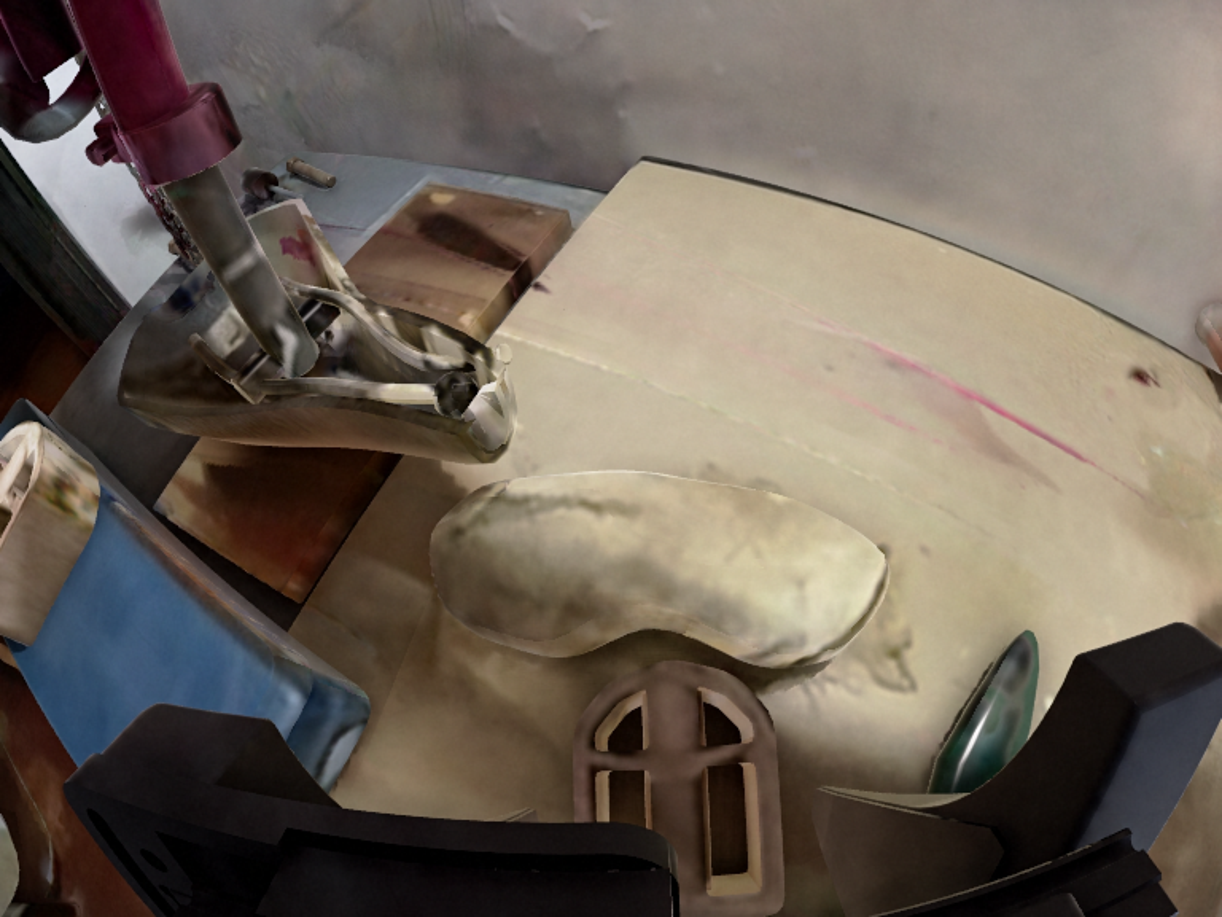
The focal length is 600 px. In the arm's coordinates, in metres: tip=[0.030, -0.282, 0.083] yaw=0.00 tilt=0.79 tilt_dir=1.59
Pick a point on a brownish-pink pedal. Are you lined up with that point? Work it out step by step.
Brownish-pink pedal: pixel (672, 731)
Going straight down, the gripper lands at: (676, 813)
Error right in the picture: about 0.000 m
Error up in the picture: about 0.024 m
Picture right, in the arm's axes = (cos(yaw), sin(yaw)) = (cos(0.00), sin(0.00)) = (1.000, 0.000)
Picture up, in the arm's axes = (-sin(yaw), cos(yaw)) = (0.000, 1.000)
Move = error right * picture right + error up * picture up = 0.000 * (1.000, 0.000) + 0.024 * (0.000, 1.000) = (0.000, 0.024) m
New position = tip + move = (0.030, -0.282) + (0.000, 0.024) = (0.030, -0.258) m
Distance to move = sqrt(0.000^2 + 0.024^2) = 0.024 m
Lined up (within 0.02 m)? 0.024 >= 0.02, so no
